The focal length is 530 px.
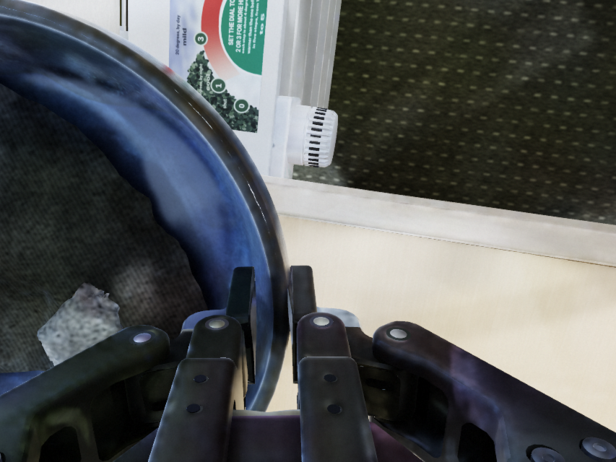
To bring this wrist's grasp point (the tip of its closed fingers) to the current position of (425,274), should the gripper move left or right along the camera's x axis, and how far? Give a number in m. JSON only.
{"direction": "right", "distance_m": 0.088}

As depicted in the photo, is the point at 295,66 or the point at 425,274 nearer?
the point at 425,274

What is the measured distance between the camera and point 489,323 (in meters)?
0.355

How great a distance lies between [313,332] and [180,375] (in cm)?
3.6

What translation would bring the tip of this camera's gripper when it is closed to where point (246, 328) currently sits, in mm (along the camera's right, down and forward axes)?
(-5, 5, -37)

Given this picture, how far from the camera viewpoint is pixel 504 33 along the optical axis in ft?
3.030

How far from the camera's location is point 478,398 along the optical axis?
108mm

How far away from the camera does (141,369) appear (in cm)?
12.1

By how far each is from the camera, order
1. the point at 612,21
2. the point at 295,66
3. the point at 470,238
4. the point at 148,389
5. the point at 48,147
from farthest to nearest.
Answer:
the point at 612,21, the point at 295,66, the point at 470,238, the point at 48,147, the point at 148,389

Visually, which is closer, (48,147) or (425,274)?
(48,147)

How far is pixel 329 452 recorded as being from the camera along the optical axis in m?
0.086

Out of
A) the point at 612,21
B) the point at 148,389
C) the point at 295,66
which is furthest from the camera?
the point at 612,21

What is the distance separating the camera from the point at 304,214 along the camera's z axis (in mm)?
346

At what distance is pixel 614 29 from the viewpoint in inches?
35.46

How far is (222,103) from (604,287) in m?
0.296

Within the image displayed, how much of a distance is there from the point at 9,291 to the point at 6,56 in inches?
3.78

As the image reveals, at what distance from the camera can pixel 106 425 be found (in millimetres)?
128

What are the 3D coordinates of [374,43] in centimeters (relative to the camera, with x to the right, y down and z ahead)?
(11.8, -33.3, 95.5)

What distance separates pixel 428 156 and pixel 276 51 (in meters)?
0.660

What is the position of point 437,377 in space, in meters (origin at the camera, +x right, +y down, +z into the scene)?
(0.028, 0.032, 0.116)

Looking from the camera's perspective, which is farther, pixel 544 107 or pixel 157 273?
pixel 544 107

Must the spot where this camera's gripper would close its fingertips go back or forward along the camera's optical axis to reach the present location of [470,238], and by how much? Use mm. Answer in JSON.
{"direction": "forward", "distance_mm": 155}

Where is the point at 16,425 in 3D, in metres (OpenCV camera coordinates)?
(-0.054, 0.036, 0.097)

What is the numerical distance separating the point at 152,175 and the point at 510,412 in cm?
15.2

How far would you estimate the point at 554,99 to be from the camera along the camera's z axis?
0.949 metres

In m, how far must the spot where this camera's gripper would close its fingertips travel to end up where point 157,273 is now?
0.053

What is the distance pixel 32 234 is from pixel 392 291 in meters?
0.228
